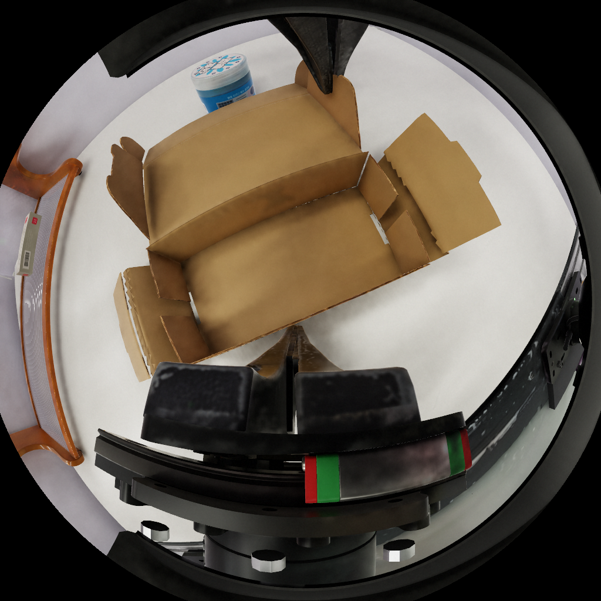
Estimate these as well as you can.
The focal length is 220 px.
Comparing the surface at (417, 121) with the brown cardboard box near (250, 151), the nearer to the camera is the surface at (417, 121).
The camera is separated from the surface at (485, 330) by 7 in.
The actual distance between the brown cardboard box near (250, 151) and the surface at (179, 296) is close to 5 in.
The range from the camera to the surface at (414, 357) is 7 in.
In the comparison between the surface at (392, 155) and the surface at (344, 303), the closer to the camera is the surface at (392, 155).
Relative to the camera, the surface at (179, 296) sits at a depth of 6 in.
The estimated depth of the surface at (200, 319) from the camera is 7 in.
